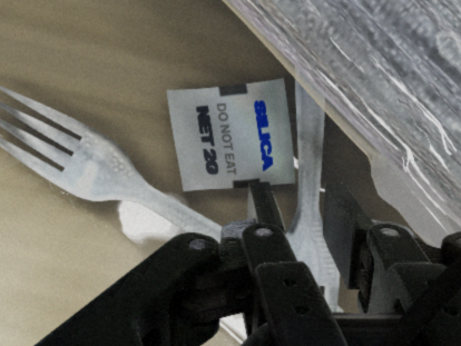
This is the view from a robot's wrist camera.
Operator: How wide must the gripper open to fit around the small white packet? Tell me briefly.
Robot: Around 44 mm, I'd say.
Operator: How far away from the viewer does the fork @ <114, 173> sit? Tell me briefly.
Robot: Around 170 mm.
